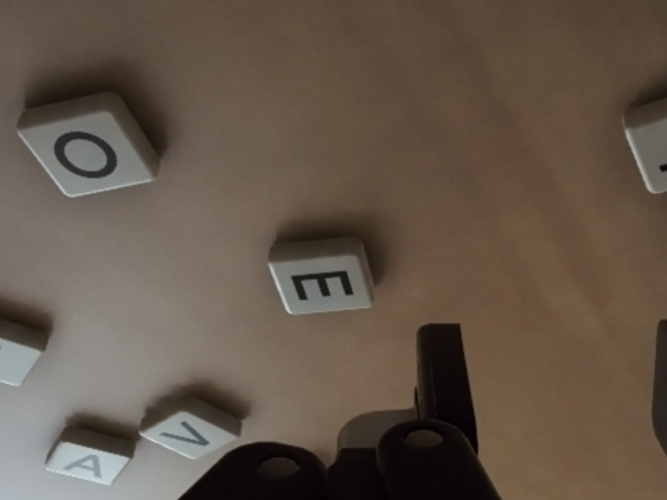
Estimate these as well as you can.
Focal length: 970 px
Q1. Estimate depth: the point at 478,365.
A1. It's 22.5 cm away.

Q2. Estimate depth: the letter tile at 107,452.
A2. It's 25.3 cm away.

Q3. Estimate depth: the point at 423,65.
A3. It's 15.8 cm away.

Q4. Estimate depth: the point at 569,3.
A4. It's 14.7 cm away.

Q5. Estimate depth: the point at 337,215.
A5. It's 18.7 cm away.

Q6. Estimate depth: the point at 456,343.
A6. It's 15.7 cm away.

